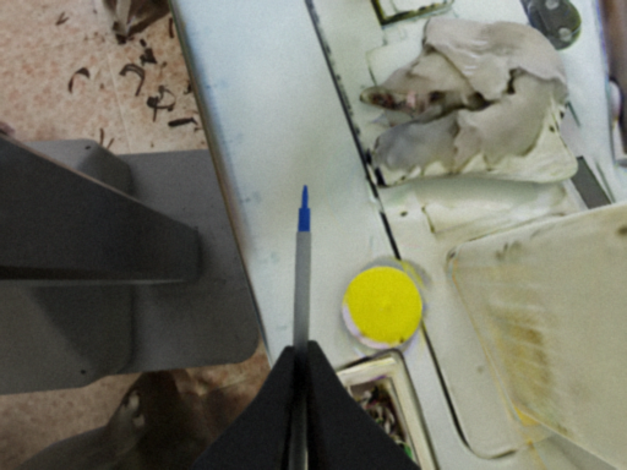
TCP lateral offset to the yellow round lid: right: 52 mm
Fingers up or down in cam image for the grey rag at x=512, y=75: up
required lateral move for the grey rag: right
the yellow round lid offset from the jaw tips along pointing direction: 88 mm
